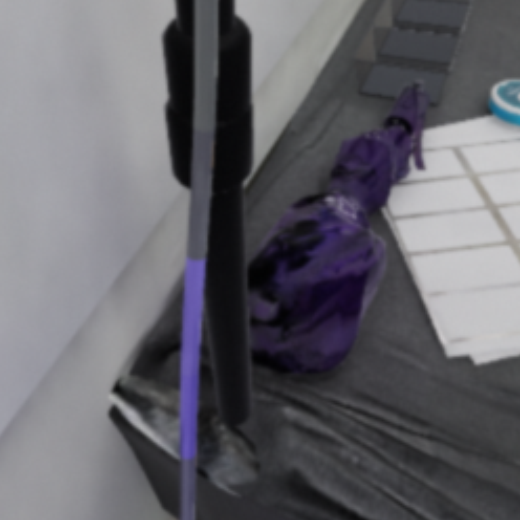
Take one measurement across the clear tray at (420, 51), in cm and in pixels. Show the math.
Actual span: about 12.8 cm
Edge pixels: (374, 16), (461, 43)
Span in the image = sqrt((461 - 374)^2 + (43 - 16)^2) = 91 px
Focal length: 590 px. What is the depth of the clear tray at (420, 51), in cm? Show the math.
Depth = focal length * actual span / span in the image = 590 * 12.8 / 91 = 83.0 cm
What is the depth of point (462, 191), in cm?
62.8
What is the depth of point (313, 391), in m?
0.477
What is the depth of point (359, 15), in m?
0.955
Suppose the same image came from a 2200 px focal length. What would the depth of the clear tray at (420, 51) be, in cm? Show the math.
Depth = focal length * actual span / span in the image = 2200 * 12.8 / 91 = 309.5 cm
